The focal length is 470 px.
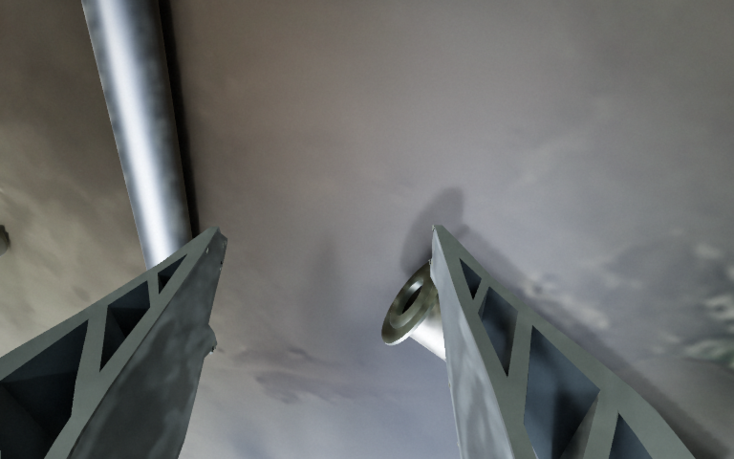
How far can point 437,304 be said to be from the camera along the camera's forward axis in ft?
0.534

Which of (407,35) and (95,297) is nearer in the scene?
(407,35)

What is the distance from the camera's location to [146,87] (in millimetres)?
159

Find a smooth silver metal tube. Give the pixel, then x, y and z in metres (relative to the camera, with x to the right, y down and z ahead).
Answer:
[126,63], at (-0.078, -0.054, 0.152)

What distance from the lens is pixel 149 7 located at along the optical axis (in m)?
0.147

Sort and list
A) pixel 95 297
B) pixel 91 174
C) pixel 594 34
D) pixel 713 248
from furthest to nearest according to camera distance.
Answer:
pixel 95 297 > pixel 91 174 > pixel 713 248 > pixel 594 34

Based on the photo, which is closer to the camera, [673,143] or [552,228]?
[673,143]

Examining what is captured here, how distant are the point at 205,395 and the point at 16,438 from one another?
30.2cm

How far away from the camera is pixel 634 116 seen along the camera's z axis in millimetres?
128

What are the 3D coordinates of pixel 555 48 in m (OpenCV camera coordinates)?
(0.050, -0.048, 0.125)

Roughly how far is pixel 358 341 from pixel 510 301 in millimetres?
175

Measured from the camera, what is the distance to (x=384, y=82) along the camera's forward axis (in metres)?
0.147

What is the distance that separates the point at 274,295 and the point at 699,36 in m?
0.190

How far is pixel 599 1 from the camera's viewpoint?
116 millimetres

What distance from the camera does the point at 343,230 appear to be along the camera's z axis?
0.190 meters

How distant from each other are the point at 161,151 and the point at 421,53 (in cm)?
10.3

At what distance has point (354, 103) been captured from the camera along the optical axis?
6.11 inches

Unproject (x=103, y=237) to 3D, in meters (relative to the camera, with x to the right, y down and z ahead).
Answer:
(-0.142, 0.004, 0.253)
